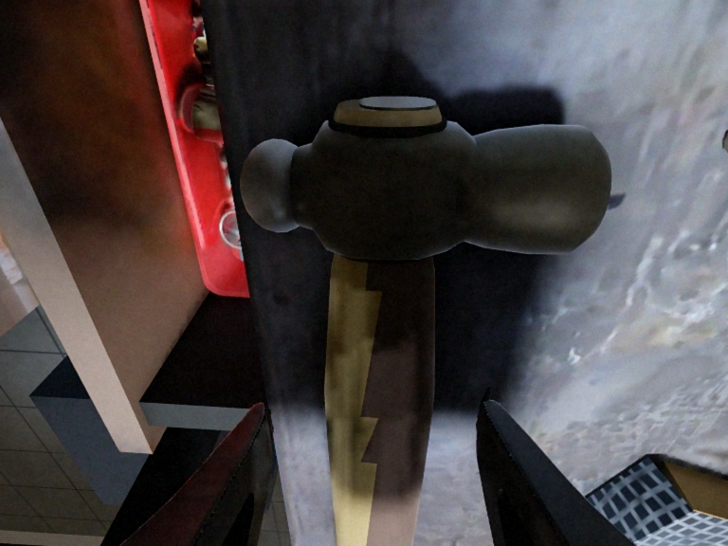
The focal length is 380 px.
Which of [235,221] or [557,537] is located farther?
[235,221]

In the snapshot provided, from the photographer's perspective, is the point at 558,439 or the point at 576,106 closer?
the point at 576,106

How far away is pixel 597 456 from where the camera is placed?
0.387 ft

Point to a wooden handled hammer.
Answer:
(438,177)

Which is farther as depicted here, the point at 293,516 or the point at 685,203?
the point at 293,516

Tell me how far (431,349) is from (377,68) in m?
0.051

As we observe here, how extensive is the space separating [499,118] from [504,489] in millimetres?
73

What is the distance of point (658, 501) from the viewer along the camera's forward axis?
0.367 feet

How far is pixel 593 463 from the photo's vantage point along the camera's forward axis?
0.120 m

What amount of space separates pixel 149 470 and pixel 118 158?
10.04 inches

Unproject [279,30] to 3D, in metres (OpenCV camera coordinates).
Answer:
(-0.013, -0.038, 0.060)

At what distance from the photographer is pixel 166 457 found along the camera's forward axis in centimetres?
31.3

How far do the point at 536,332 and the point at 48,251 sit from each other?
163 millimetres

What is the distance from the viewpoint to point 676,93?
62 millimetres

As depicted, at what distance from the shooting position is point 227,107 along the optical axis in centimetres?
6.7

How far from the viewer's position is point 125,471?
0.800 metres

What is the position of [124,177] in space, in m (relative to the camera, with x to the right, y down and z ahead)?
(-0.106, -0.042, 0.170)

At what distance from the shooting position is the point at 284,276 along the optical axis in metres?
0.086
